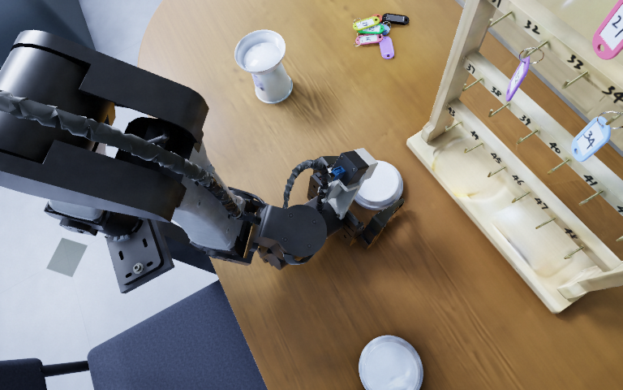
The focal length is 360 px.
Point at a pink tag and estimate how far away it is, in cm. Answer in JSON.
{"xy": [366, 41], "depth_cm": 65.3}
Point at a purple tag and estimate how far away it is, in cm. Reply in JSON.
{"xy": [522, 67], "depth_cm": 30.6}
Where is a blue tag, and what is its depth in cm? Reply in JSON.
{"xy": [593, 133], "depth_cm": 28.2}
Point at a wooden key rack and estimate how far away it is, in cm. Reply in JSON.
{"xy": [513, 223], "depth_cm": 49.4}
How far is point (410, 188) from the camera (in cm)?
54.9
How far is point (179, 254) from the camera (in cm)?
72.4
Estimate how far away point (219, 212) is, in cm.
33.9
